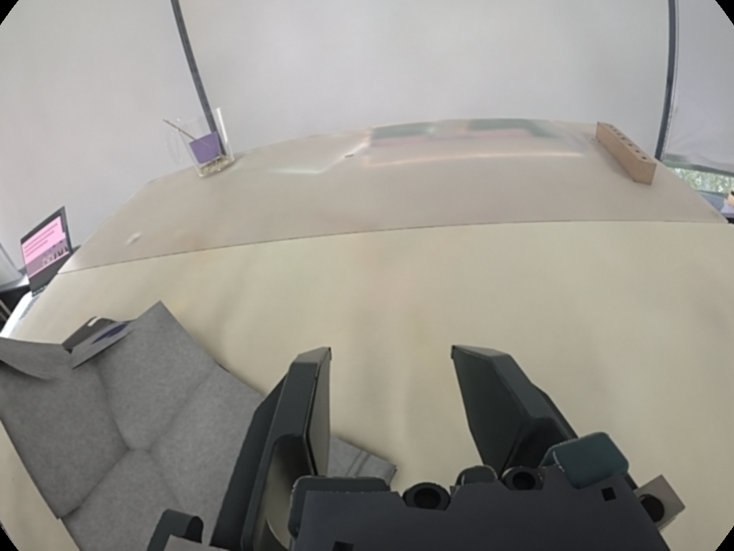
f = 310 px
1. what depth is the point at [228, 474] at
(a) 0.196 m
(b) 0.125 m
(b)
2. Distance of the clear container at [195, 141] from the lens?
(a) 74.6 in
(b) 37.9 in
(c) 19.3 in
(c)
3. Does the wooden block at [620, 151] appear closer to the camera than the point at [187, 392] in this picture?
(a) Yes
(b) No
(b)
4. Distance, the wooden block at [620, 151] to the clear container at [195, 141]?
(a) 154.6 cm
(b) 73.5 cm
(b)
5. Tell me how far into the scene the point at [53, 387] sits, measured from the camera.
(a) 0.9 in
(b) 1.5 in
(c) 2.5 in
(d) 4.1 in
(d)
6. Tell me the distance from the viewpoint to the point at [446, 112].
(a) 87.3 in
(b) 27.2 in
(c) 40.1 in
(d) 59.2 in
(b)
